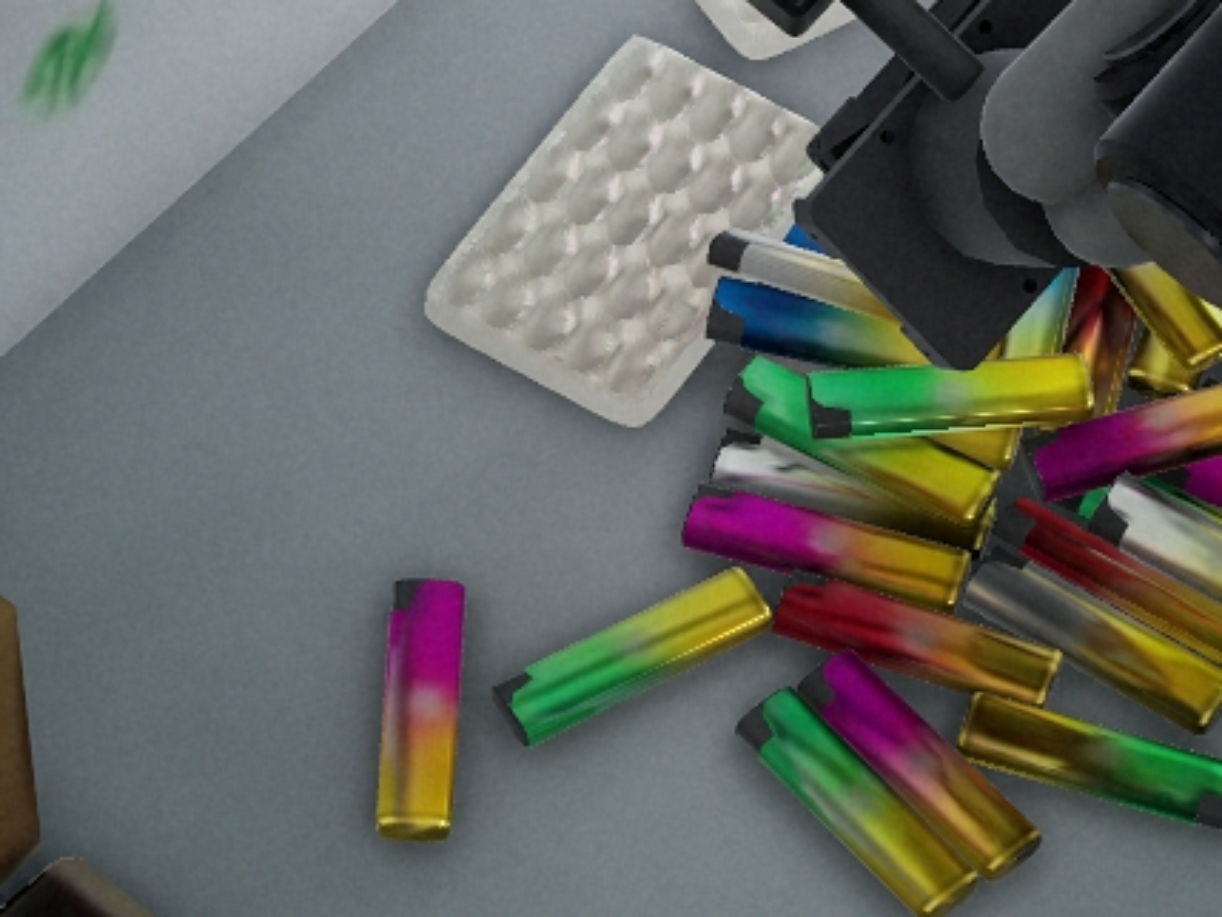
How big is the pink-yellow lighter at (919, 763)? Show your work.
True size ~ 8.2 cm
Endpoints: (820, 664), (1019, 862)
Size in the image = sqrt((1019 - 820)**2 + (862 - 664)**2) = 281 px
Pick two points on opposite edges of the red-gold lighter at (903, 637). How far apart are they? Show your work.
True size ~ 8.1 cm
Endpoints: (781, 599), (1056, 685)
Size in the image = sqrt((1056 - 781)**2 + (685 - 599)**2) = 288 px
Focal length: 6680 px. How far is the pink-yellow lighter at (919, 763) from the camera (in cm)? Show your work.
Distance from the camera = focal length * true size / size in the image = 6680 * 8.2 / 281 = 194.9 cm
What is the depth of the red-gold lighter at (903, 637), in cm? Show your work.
Distance from the camera = focal length * true size / size in the image = 6680 * 8.1 / 288 = 187.9 cm
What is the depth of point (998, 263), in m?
1.767
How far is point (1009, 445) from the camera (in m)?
1.910
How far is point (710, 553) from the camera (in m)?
1.892
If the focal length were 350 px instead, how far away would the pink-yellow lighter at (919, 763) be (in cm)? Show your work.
Distance from the camera = focal length * true size / size in the image = 350 * 8.2 / 281 = 10.2 cm
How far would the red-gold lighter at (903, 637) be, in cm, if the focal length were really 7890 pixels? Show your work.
Distance from the camera = focal length * true size / size in the image = 7890 * 8.1 / 288 = 221.9 cm
